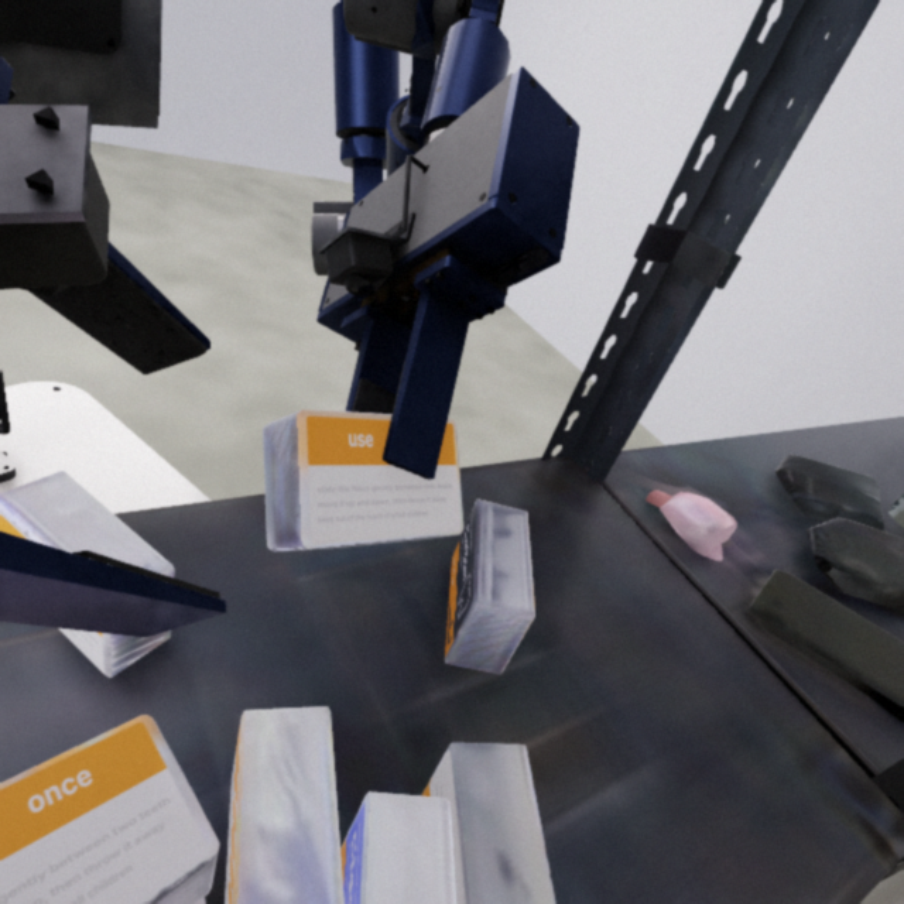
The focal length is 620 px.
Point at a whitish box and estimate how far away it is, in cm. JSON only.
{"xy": [290, 825], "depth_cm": 21.4}
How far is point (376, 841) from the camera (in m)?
0.22
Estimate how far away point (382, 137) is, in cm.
62.5
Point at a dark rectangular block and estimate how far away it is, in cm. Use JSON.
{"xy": [834, 622], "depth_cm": 47.1}
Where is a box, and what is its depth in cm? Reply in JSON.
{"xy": [319, 493], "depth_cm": 24.8}
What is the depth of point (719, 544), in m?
0.53
